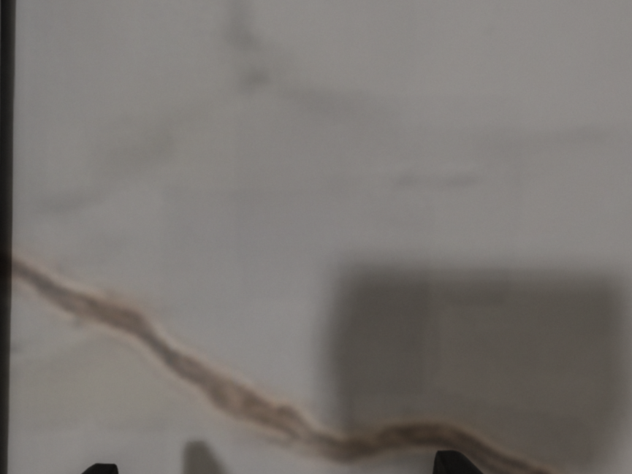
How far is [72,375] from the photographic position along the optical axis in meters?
0.146

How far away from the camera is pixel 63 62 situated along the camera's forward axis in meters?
0.131

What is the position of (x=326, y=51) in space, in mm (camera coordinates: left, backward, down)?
(-1, -132, -27)

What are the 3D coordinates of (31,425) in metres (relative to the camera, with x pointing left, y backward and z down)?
(0.047, -0.148, 0.031)

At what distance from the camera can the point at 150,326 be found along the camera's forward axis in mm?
144

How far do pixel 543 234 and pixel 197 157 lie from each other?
55 mm

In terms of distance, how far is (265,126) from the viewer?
135 mm

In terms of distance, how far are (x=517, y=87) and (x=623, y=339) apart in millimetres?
46

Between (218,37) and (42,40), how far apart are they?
0.025 m

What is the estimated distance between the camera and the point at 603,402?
151mm

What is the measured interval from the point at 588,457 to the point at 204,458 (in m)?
0.065

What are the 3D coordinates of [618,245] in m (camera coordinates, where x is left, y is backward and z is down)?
(-0.048, -0.143, 0.001)

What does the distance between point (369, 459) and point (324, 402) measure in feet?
0.044

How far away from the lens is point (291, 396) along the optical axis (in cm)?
14.9

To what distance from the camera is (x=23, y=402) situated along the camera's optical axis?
14.7 centimetres

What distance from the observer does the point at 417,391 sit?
0.149 m

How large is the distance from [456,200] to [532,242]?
0.014 m

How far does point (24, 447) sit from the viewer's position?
14.9cm
